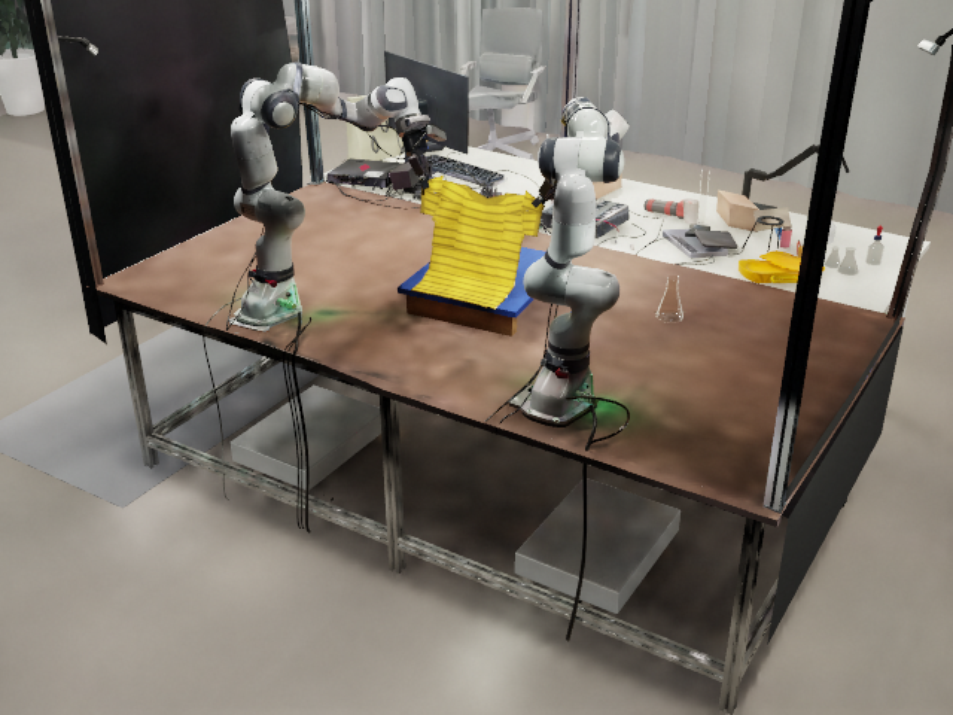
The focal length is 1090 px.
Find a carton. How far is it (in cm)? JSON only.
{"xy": [740, 206], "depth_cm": 406.0}
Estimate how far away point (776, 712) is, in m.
2.972
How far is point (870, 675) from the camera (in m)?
3.090
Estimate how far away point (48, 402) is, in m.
4.400
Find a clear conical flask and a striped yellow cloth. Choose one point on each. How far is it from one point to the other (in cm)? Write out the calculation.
Clear conical flask: pixel (669, 307), depth ≈ 340.4 cm
Striped yellow cloth: pixel (489, 276), depth ≈ 342.4 cm
Gap across the image ≈ 57.1 cm
Depth gap = 342.4 − 340.4 = 2.0 cm
Straight-line distance = √(gap across the image² + depth gap²) = √(57.1² + 2.0²) = 57.1 cm
